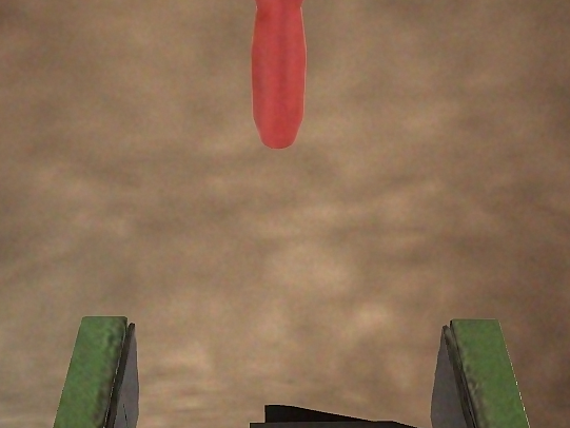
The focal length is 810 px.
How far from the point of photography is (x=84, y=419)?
0.108m

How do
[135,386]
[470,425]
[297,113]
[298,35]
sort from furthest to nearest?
[297,113], [298,35], [135,386], [470,425]

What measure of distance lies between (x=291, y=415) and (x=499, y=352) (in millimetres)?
291

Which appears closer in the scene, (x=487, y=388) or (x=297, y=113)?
(x=487, y=388)

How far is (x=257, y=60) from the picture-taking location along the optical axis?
0.224 metres

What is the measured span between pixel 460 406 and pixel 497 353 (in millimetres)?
11

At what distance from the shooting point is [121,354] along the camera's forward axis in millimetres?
119

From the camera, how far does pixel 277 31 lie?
21.4 cm

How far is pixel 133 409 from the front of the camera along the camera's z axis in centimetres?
12.9

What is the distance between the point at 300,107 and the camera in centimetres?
24.0

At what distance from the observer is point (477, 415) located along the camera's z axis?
109 mm

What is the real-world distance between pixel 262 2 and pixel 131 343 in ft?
0.378

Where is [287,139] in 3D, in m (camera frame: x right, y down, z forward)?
(0.001, -0.023, 0.247)

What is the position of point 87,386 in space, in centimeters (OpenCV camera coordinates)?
(-2.8, 2.4, 11.3)

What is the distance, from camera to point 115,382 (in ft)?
0.375

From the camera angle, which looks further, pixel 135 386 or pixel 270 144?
pixel 270 144

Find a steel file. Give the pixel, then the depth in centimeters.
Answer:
(280, 103), 23.3 centimeters
